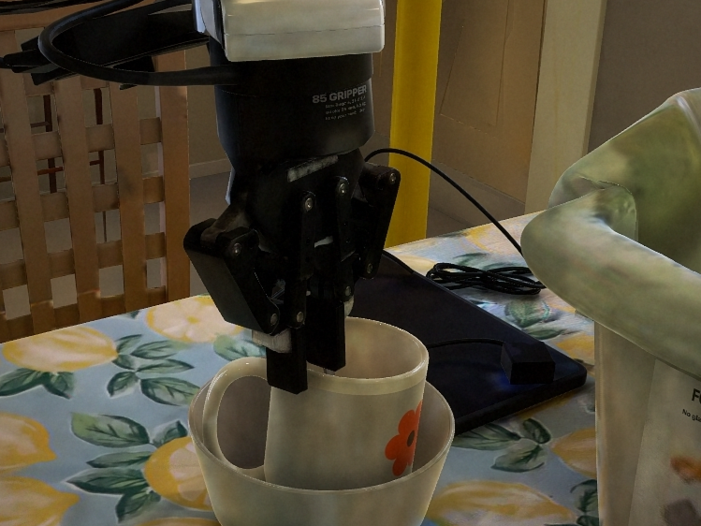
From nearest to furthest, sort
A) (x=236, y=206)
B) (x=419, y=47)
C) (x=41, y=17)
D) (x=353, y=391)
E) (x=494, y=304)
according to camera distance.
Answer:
(x=236, y=206), (x=353, y=391), (x=494, y=304), (x=41, y=17), (x=419, y=47)

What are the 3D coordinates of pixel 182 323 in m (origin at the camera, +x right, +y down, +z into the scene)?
(-0.125, 0.045, 0.904)

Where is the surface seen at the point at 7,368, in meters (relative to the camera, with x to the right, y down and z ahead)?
(-0.234, 0.072, 0.833)

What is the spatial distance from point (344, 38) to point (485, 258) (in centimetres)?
57.6

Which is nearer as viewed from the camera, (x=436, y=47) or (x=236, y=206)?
(x=236, y=206)

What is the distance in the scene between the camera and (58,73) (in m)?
0.559

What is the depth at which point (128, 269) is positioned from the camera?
4.412 feet

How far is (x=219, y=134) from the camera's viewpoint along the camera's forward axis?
1.853ft

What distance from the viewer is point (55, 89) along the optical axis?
1260mm

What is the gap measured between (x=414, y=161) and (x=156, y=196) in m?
0.573

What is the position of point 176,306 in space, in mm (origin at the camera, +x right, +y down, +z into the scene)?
(-132, 33, 929)

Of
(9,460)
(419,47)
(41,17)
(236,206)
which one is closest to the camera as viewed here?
(236,206)

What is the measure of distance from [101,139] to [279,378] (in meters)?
0.743

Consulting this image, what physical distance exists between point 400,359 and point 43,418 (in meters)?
0.244

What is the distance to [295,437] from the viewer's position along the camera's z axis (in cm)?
64.1

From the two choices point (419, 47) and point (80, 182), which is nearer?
point (80, 182)

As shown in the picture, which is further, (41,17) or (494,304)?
(41,17)

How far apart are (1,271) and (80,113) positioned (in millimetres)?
183

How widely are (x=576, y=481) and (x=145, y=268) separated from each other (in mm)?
725

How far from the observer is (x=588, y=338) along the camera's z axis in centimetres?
91.2

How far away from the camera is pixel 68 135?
4.183 ft

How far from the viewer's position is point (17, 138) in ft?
4.087

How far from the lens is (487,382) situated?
0.824 metres
